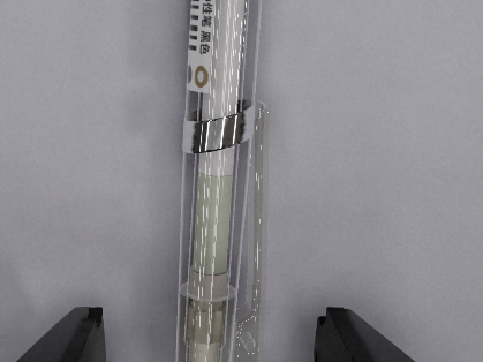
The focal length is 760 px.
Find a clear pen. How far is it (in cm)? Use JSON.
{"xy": [212, 210], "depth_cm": 12.5}
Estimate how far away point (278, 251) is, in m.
0.14
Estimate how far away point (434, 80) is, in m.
0.13
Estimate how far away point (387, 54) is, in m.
0.13
